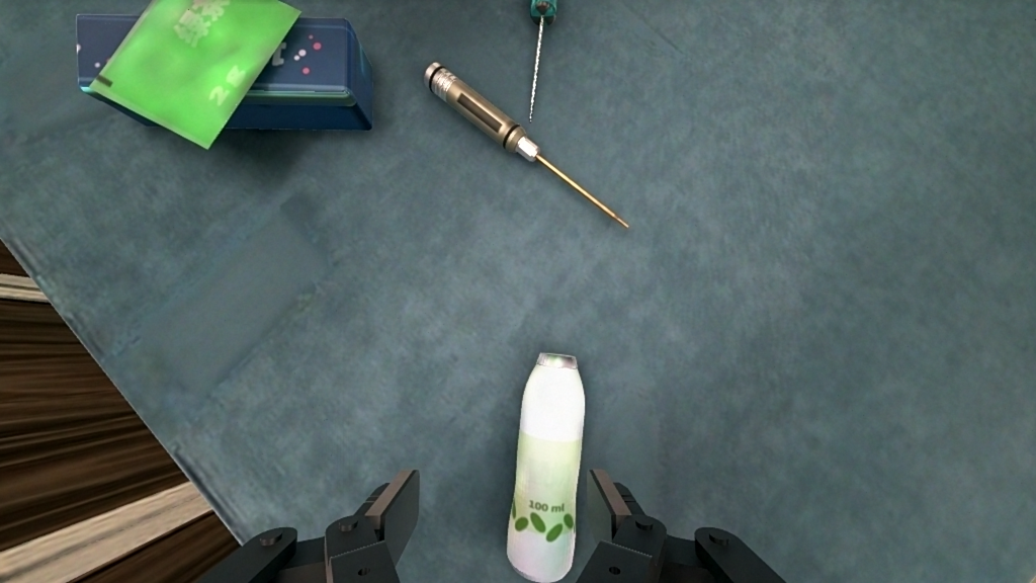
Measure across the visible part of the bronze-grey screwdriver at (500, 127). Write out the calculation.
Real size ≈ 17.0 cm
Endpoints: (426, 69), (628, 227)
Size in the image = √((628 − 426)² + (227 − 69)²) = 256 px
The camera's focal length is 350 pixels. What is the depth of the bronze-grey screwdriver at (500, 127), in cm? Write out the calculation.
Depth = focal length × real size / size in the image = 350 × 17.0 / 256 = 23.2 cm
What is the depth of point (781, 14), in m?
0.261
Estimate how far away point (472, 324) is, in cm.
22.8
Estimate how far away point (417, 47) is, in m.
0.252
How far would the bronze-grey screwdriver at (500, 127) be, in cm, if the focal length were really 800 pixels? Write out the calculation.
Depth = focal length × real size / size in the image = 800 × 17.0 / 256 = 53.1 cm
